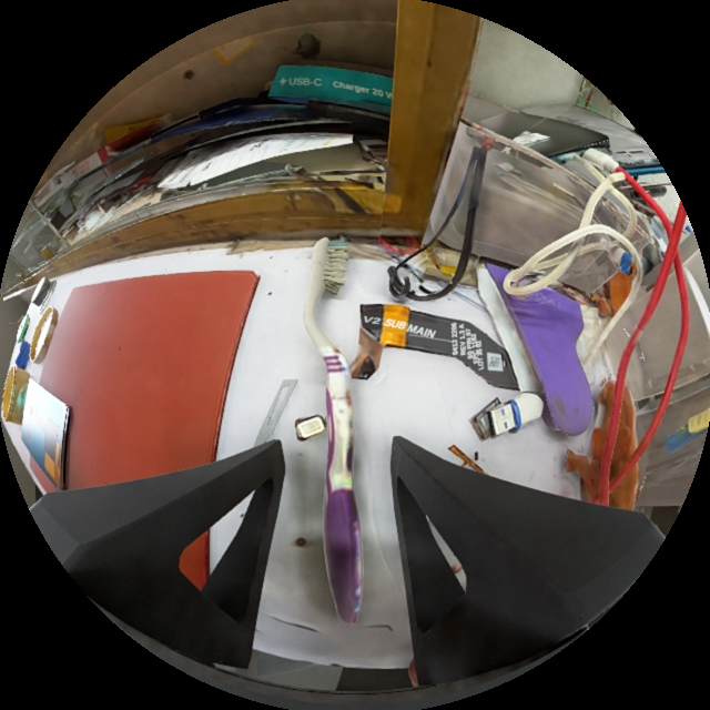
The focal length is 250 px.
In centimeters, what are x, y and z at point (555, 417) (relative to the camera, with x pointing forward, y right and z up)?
(8.5, 9.1, -2.8)

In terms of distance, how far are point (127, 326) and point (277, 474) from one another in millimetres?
142

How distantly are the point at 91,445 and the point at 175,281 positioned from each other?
0.123 m

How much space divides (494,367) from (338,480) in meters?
0.086

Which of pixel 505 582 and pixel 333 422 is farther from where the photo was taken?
pixel 333 422

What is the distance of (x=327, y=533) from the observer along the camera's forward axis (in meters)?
0.073

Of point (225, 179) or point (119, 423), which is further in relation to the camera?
point (225, 179)

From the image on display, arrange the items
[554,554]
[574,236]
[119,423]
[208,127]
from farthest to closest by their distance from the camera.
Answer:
[208,127], [119,423], [574,236], [554,554]

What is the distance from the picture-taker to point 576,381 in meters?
0.091

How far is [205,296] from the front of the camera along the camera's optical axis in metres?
0.119

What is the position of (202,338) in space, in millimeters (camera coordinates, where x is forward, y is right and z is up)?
(110, -78, 8)

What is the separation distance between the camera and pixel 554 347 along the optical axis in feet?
0.330

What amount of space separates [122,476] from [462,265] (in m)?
0.219

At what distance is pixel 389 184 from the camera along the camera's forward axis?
9.4cm

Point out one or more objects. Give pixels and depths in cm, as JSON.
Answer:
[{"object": "handwritten note paper", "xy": [208, 166], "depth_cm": 11.7}, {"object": "white cable", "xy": [619, 260], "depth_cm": 5.7}, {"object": "red cable", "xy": [605, 469], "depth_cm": 5.5}]

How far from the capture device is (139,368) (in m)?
0.104

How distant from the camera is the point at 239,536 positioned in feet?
0.178

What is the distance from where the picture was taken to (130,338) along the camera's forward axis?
0.111m
